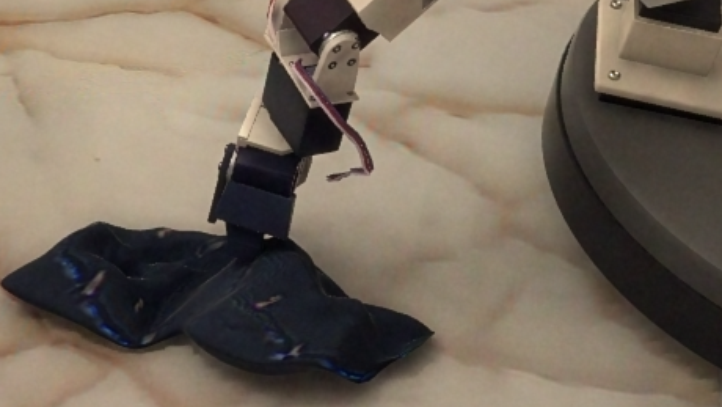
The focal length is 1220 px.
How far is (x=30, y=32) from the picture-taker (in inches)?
31.10

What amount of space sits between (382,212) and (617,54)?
0.159 metres

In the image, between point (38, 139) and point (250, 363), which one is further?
point (38, 139)

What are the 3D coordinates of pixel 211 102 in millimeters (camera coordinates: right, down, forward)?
(-94, -63, 764)

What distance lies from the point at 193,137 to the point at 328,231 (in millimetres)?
108

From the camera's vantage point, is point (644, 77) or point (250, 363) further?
point (644, 77)

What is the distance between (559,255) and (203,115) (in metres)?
0.232

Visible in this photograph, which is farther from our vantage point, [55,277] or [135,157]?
[135,157]

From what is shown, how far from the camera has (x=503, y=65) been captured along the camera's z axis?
2.719 feet

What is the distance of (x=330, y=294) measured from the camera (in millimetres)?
643

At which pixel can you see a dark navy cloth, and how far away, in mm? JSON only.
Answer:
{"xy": [98, 282], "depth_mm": 615}

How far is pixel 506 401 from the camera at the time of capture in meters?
0.633

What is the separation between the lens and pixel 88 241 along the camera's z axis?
0.627 meters

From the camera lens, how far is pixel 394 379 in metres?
0.633

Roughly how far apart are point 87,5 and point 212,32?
88 mm

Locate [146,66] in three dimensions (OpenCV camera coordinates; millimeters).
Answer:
(-138, -88, 781)

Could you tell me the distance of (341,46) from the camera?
0.556 m

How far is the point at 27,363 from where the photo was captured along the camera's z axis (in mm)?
607
